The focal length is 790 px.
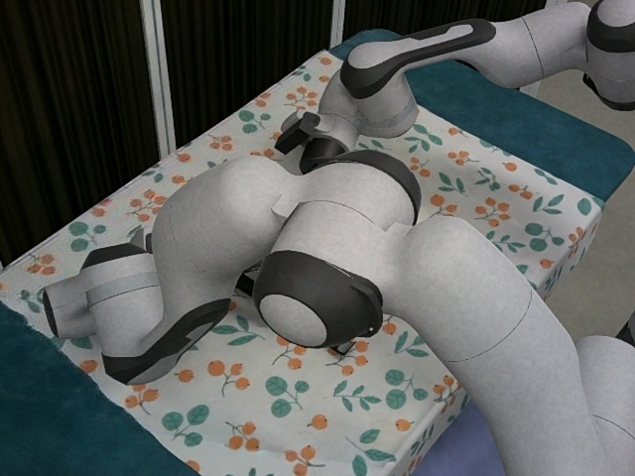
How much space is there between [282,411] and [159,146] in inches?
40.73

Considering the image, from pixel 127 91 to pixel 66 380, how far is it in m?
0.82

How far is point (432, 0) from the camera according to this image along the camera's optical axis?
2.26 meters

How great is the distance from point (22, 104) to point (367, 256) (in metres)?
1.08

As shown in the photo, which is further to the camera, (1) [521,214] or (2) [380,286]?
(1) [521,214]

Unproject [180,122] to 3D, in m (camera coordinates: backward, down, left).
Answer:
(-2.045, -0.298, 0.355)

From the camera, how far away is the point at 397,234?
0.72 m

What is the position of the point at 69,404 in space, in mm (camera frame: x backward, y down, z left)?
(-1191, 250, 372)

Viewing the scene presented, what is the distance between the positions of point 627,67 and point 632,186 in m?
1.56

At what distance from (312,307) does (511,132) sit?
111.5 cm

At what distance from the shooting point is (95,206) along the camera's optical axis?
1.46m

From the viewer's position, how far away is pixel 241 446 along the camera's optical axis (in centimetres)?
116.0

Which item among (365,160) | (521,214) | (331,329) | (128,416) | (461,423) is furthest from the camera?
(461,423)

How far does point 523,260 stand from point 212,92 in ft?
3.31

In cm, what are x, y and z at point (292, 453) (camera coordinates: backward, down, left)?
(-115.7, 31.5, 3.7)

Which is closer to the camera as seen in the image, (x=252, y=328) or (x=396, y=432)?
(x=396, y=432)

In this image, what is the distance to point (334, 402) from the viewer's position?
1.22 metres

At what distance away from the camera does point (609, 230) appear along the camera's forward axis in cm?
251.0

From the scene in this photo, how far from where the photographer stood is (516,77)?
1.31m

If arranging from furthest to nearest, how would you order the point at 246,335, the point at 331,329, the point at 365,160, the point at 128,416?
the point at 246,335 > the point at 128,416 > the point at 365,160 > the point at 331,329

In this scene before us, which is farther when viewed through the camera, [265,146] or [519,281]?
[265,146]

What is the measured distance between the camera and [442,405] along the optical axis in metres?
1.23

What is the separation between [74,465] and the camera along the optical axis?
1127 millimetres
